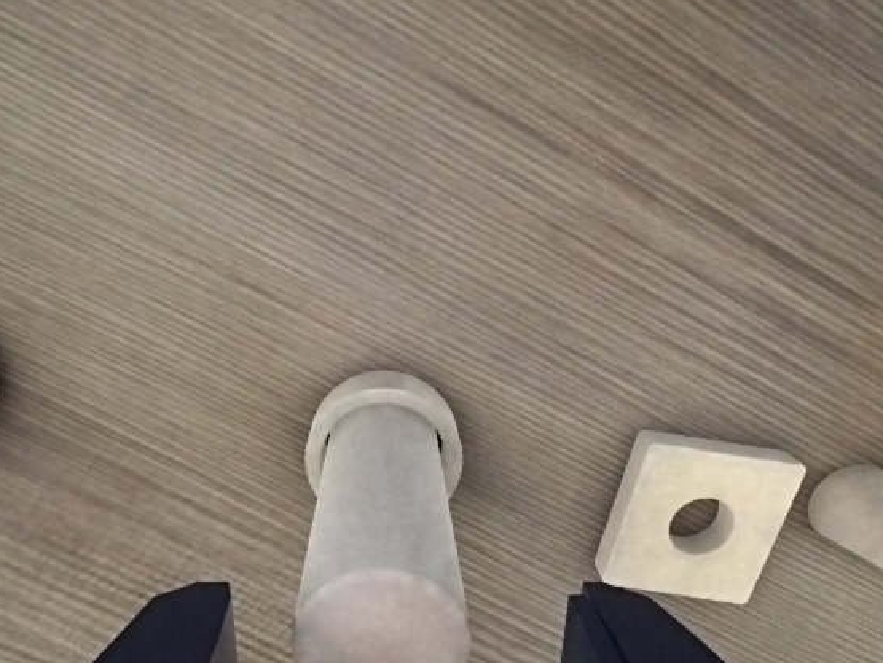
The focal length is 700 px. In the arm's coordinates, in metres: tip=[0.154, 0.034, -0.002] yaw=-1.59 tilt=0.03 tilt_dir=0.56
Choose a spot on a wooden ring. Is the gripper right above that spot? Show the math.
Wooden ring: at (380, 386)
Going straight down, the gripper lands at: (394, 433)
Error right in the image ≈ -0.003 m
Error up in the image ≈ 0.019 m
Image right, in the arm's axes = (cos(yaw), sin(yaw)) = (cos(-1.59), sin(-1.59)) = (-0.019, -1.000)
Image up, in the arm's axes = (-sin(yaw), cos(yaw)) = (1.000, -0.019)
Move = error right × image right + error up × image up = -0.003 × (-0.019, -1.000) + 0.019 × (1.000, -0.019) = (0.019, 0.003) m
New position = tip + move = (0.154, 0.034) + (0.019, 0.003) = (0.173, 0.037) m
Distance to move = √(0.019² + 0.003²) = 0.019 m
Lined up (within 0.02 m)? 0.019 < 0.02, so yes
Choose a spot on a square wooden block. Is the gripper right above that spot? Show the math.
Square wooden block: at (753, 507)
Going straight down, the gripper lands at: (394, 433)
Error right in the image ≈ 0.098 m
Error up in the image ≈ -0.016 m
Image right, in the arm's axes = (cos(yaw), sin(yaw)) = (cos(-1.59), sin(-1.59)) = (-0.019, -1.000)
Image up, in the arm's axes = (-sin(yaw), cos(yaw)) = (1.000, -0.019)
Move = error right × image right + error up × image up = 0.098 × (-0.019, -1.000) + (-0.016) × (1.000, -0.019) = (-0.018, -0.098) m
New position = tip + move = (0.154, 0.034) + (-0.018, -0.098) = (0.136, -0.064) m
Distance to move = √((-0.018)² + (-0.098)²) = 0.100 m
Lined up (within 0.02 m)? 0.100 ≥ 0.02, so no
